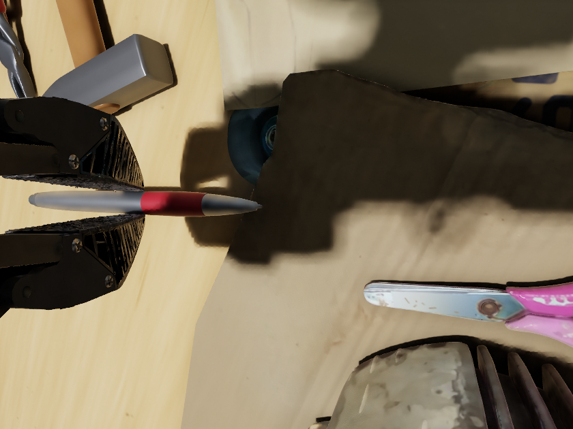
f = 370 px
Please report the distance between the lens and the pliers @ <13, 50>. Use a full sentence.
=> The pliers @ <13, 50> lies at roughly 251 millimeters from the camera.
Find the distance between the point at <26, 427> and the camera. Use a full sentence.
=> The estimated depth of the point at <26, 427> from the camera is 327 millimeters.
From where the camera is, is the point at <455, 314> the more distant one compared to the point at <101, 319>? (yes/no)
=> No.
